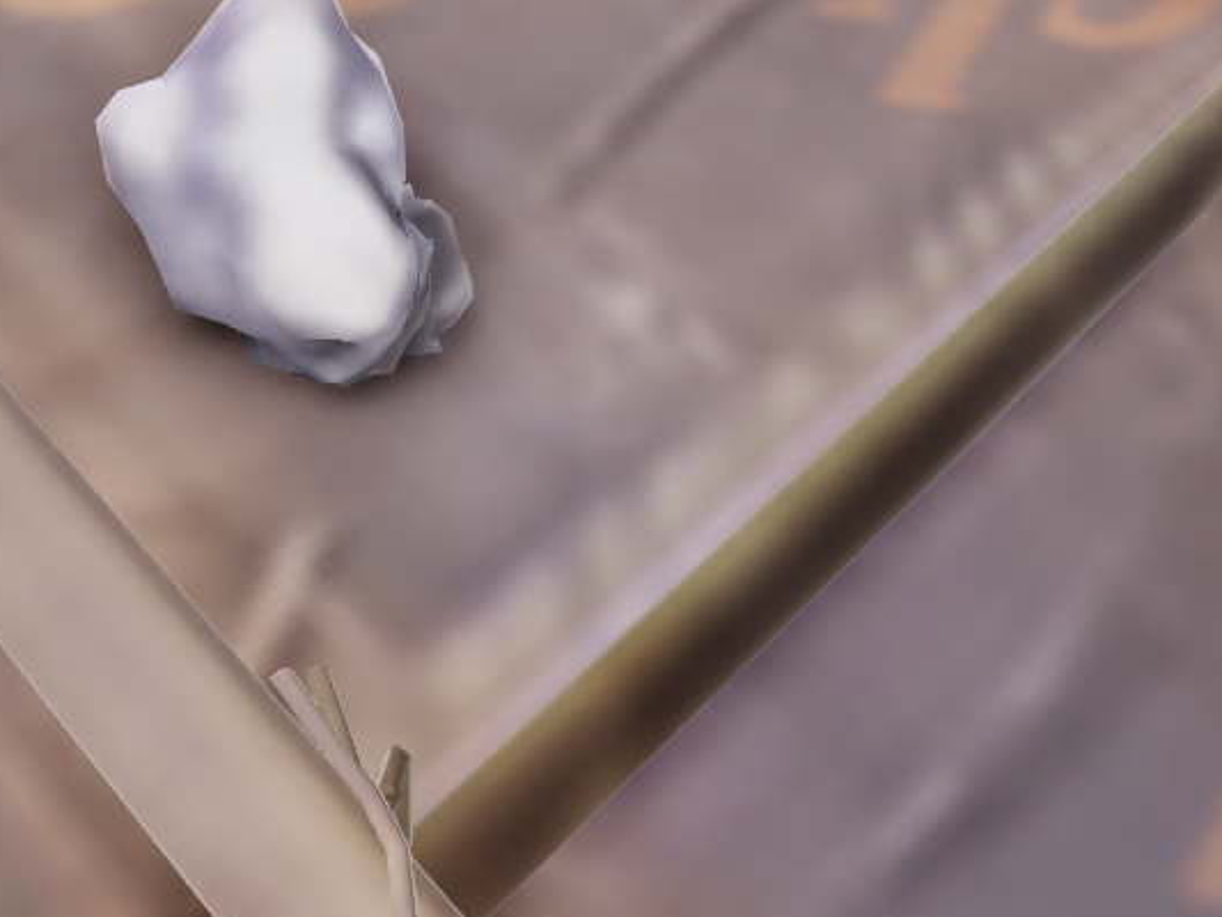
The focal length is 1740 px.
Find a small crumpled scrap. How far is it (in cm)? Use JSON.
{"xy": [308, 267], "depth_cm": 14.4}
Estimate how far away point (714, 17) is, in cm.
18.3
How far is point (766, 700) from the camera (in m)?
0.137
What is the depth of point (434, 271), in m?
0.152
